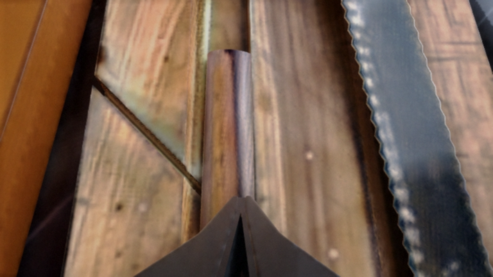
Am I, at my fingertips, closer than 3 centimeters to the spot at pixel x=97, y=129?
No.

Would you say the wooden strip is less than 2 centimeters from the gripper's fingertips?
No.

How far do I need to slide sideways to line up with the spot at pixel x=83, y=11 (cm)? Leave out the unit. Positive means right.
-8.1

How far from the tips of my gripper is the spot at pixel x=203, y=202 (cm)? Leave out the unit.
1.4

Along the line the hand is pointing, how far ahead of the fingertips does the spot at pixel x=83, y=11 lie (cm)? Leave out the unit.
11.6

